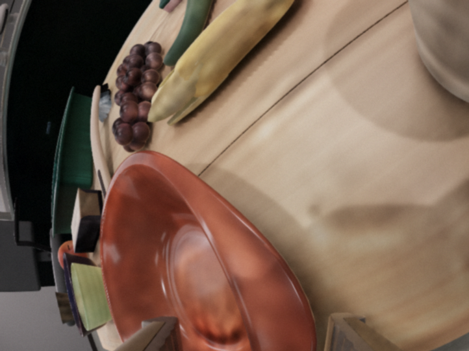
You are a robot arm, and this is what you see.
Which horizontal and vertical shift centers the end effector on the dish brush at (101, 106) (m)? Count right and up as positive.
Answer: (-0.262, 0.217)
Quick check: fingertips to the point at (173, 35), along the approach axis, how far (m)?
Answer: 0.114
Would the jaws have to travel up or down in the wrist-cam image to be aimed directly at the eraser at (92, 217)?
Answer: up
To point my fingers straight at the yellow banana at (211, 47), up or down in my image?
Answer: up
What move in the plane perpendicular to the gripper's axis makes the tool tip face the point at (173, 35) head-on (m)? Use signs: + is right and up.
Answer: (-0.090, 0.242)
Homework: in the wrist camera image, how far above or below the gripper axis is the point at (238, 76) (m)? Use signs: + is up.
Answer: 0.134
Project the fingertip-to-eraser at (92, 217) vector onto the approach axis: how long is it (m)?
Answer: 0.193
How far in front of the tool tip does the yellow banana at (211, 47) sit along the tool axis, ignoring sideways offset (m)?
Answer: 0.029
